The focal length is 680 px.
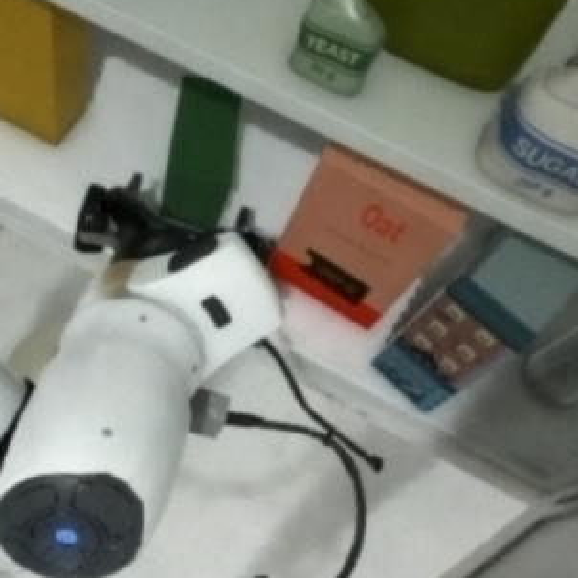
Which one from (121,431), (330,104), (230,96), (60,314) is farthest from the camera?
(60,314)

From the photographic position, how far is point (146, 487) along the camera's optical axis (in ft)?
0.967

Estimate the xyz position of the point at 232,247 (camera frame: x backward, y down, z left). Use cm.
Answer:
(-38.0, -2.2, 3.4)

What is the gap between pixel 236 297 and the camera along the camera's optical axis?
0.391 m

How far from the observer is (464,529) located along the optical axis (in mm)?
1193

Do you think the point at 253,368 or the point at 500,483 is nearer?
the point at 500,483

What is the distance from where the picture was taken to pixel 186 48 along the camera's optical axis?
44.4cm

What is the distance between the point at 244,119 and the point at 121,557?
560mm

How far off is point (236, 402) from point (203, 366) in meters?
0.792

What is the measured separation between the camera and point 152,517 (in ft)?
0.982

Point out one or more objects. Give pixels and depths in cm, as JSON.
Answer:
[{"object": "blue brown box", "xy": [422, 360], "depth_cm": 60.4}]

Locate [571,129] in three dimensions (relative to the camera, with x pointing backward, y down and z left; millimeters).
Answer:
(-415, -87, -151)

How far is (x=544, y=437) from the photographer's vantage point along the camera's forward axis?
2.216 ft

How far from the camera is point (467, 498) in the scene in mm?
1222

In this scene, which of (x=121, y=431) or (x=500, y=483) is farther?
(x=500, y=483)

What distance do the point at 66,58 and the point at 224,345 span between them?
356 millimetres

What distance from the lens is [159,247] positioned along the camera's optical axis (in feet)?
1.433

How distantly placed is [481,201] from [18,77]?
0.430 m
